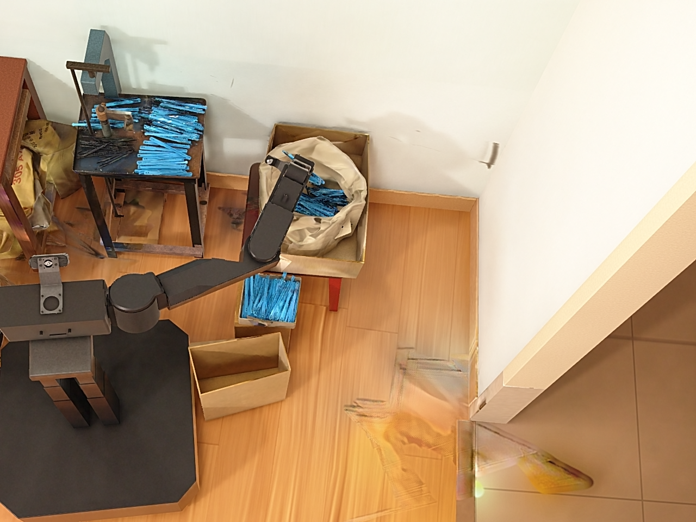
Question: How far off is pixel <134, 416> from the small cardboard box at <248, 385>, in m?
Answer: about 0.38 m

Question: How much larger is the depth of pixel <217, 165> than that of the tangled blue strips at <168, 137>, in m?
Answer: about 0.55 m

Question: What is the distance between the camera and pixel <428, 79>, in m?
Answer: about 2.90 m

